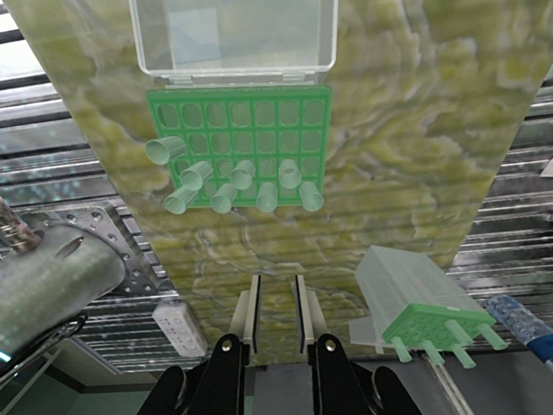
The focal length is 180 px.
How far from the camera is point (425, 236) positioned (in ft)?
1.106

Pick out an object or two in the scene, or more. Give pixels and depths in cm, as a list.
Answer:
- white power strip [184, 340]: 47.0 cm
- clear water bottle [504, 311]: 39.4 cm

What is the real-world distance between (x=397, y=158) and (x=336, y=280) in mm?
274

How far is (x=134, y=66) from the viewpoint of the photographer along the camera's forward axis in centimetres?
21.4

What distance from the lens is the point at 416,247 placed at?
34.9 cm

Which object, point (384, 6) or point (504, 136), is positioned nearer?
point (384, 6)

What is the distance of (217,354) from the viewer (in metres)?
0.073

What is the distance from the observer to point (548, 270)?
39.4cm

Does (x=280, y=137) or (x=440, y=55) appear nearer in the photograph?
(x=280, y=137)

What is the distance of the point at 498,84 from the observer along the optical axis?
0.222 meters

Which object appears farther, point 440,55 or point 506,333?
point 506,333

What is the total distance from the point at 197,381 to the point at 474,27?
0.388 meters

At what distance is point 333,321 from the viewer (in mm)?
473

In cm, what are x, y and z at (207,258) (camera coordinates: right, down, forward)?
(-14.1, 10.3, 36.4)

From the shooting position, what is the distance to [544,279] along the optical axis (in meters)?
0.395

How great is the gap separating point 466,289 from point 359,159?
439 mm

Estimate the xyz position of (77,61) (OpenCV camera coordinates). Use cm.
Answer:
(-23.6, -17.2, 21.1)

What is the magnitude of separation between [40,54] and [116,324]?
1.947 ft
